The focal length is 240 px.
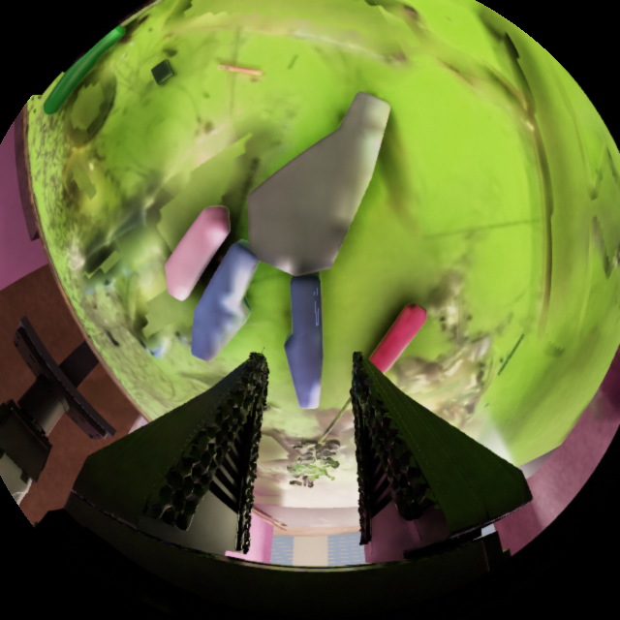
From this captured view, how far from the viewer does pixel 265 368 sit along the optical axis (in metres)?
0.098

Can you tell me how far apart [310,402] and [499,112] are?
0.216 m

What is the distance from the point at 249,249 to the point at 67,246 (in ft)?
0.524

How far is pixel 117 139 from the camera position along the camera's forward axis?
8.5cm

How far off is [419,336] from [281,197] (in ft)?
0.378

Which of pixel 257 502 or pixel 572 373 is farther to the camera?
pixel 257 502

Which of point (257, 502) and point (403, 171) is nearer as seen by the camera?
point (403, 171)

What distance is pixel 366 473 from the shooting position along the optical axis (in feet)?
0.217

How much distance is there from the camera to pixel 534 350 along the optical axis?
0.150 metres

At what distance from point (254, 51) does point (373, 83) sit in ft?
0.204

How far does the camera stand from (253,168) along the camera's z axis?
0.100 metres

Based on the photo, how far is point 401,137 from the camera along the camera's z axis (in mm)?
91

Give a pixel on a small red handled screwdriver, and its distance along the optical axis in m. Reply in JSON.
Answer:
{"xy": [400, 333], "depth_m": 0.126}

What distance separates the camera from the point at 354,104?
74 millimetres

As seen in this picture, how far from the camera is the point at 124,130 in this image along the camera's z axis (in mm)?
83

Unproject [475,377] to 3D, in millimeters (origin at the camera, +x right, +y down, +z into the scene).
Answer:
(136, 55, 162)

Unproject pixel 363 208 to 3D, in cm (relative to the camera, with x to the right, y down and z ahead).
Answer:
(2.6, -4.9, 10.9)
